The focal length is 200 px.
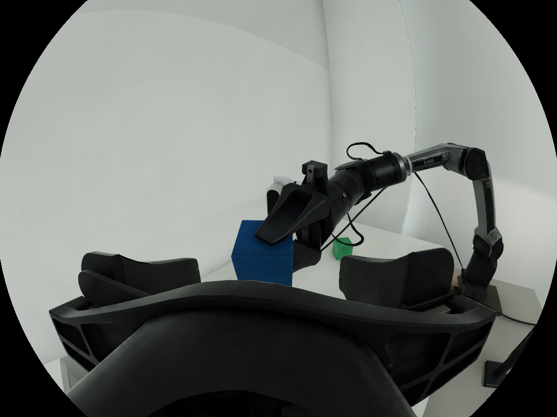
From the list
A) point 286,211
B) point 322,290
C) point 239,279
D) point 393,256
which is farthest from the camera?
point 393,256

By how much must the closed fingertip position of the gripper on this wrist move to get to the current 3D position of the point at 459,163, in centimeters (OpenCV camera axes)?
(32.9, -12.4, 12.1)

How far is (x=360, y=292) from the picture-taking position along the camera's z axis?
8.3 centimetres

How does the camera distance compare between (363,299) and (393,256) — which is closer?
(363,299)

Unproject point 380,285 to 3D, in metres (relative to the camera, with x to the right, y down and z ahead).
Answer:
(0.040, 0.030, 0.065)

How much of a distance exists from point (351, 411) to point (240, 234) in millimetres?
169

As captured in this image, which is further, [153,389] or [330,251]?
[330,251]

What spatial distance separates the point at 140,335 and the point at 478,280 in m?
0.678

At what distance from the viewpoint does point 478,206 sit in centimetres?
28.8

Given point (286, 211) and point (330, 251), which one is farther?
point (330, 251)

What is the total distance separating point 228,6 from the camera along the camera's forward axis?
0.325m

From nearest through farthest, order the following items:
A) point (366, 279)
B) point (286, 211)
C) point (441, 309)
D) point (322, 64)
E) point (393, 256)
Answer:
1. point (441, 309)
2. point (366, 279)
3. point (286, 211)
4. point (393, 256)
5. point (322, 64)

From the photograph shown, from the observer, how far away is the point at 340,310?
0.086 feet

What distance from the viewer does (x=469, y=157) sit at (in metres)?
0.218

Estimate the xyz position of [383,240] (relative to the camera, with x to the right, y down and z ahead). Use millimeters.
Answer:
(391, 118, 647)

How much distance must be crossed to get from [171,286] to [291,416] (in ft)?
0.259

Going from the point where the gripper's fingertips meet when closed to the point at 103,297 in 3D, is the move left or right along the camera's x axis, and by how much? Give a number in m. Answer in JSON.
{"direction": "left", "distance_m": 0.049}

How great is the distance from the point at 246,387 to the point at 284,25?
84.6cm

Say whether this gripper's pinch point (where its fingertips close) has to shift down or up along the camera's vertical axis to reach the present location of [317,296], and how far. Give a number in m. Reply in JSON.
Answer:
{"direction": "up", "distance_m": 0.028}

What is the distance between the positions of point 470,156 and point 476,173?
0.039 meters

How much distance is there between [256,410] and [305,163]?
19.3cm

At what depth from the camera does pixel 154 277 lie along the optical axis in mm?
68

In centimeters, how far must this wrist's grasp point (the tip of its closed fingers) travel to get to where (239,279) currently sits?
6.6

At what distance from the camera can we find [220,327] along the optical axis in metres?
0.020

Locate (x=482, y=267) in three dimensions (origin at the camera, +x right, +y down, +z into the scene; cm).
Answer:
(55.3, 16.1, 30.0)

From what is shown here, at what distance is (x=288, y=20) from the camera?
0.500 metres

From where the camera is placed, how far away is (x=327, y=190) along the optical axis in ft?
0.660
